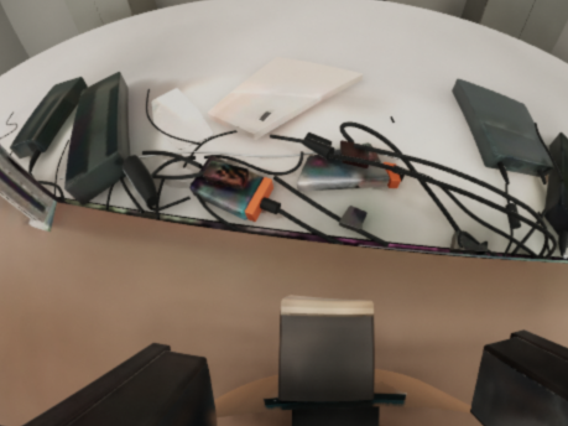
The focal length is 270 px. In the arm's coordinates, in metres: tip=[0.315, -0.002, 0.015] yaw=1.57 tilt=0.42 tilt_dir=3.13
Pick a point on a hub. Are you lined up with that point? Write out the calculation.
Hub: at (236, 183)
Where the gripper would land: (336, 369)
Error right in the picture ≈ -0.085 m
Error up in the picture ≈ 0.162 m
Picture right, in the arm's axes = (cos(yaw), sin(yaw)) = (cos(1.57), sin(1.57)) = (0.001, 1.000)
Picture up, in the arm's axes = (-sin(yaw), cos(yaw)) = (-1.000, 0.001)
Move = error right × picture right + error up × picture up = -0.085 × (0.001, 1.000) + 0.162 × (-1.000, 0.001) = (-0.162, -0.085) m
New position = tip + move = (0.315, -0.002) + (-0.162, -0.085) = (0.153, -0.087) m
Length of the move = √((-0.162)² + (-0.085)²) = 0.183 m
Lined up (within 0.02 m)? 0.183 ≥ 0.02, so no
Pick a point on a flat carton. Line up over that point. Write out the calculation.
Flat carton: at (271, 99)
Where the gripper would land: (336, 369)
Error right in the picture ≈ -0.065 m
Error up in the picture ≈ 0.317 m
Picture right, in the arm's axes = (cos(yaw), sin(yaw)) = (cos(1.57), sin(1.57)) = (0.001, 1.000)
Picture up, in the arm's axes = (-sin(yaw), cos(yaw)) = (-1.000, 0.001)
Move = error right × picture right + error up × picture up = -0.065 × (0.001, 1.000) + 0.317 × (-1.000, 0.001) = (-0.317, -0.065) m
New position = tip + move = (0.315, -0.002) + (-0.317, -0.065) = (-0.002, -0.067) m
Length of the move = √((-0.317)² + (-0.065)²) = 0.324 m
Lined up already (within 0.02 m)? 0.324 ≥ 0.02, so no
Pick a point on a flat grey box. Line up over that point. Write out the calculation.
Flat grey box: at (504, 133)
Where the gripper would land: (336, 369)
Error right in the picture ≈ 0.268 m
Error up in the picture ≈ 0.259 m
Picture right, in the arm's axes = (cos(yaw), sin(yaw)) = (cos(1.57), sin(1.57)) = (0.001, 1.000)
Picture up, in the arm's axes = (-sin(yaw), cos(yaw)) = (-1.000, 0.001)
Move = error right × picture right + error up × picture up = 0.268 × (0.001, 1.000) + 0.259 × (-1.000, 0.001) = (-0.259, 0.268) m
New position = tip + move = (0.315, -0.002) + (-0.259, 0.268) = (0.056, 0.266) m
Length of the move = √((-0.259)² + 0.268²) = 0.373 m
Lined up already (within 0.02 m)? 0.373 ≥ 0.02, so no
